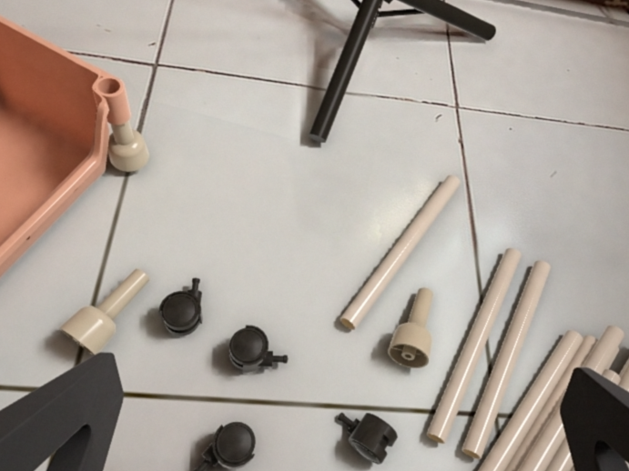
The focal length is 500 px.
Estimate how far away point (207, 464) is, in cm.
42.7
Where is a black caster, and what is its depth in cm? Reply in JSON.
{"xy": [228, 449], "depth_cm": 42.3}
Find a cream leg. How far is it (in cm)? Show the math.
Pixel: (86, 328)
Edge pixels: (76, 342), (145, 273)
Size in pixels = sqrt((145 - 76)**2 + (342 - 273)**2) = 98 px
Actual size ~ 8.6 cm
Distance from the camera = focal length * actual size / size in pixels = 500 * 8.6 / 98 = 43.9 cm
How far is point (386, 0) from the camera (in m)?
0.656
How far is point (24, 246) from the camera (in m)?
0.483
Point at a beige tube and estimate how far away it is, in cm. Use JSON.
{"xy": [514, 339], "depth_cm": 53.2}
